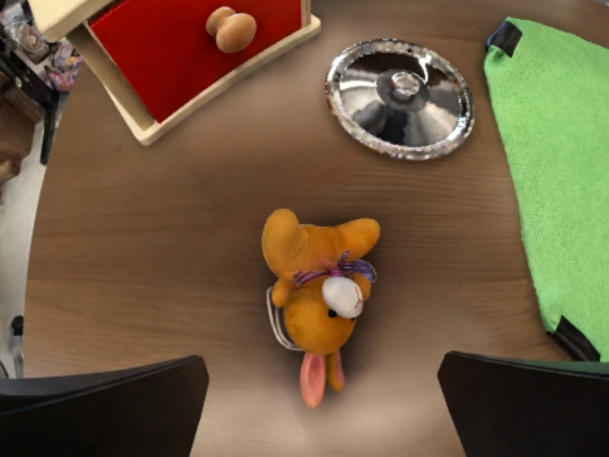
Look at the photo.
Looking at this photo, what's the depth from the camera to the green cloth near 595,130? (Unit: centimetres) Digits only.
18.7
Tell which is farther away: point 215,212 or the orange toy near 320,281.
point 215,212
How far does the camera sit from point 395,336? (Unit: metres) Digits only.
0.158
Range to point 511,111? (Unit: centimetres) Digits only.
19.0
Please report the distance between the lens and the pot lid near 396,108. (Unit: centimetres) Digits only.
18.8
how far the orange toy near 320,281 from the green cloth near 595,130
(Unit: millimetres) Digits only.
248
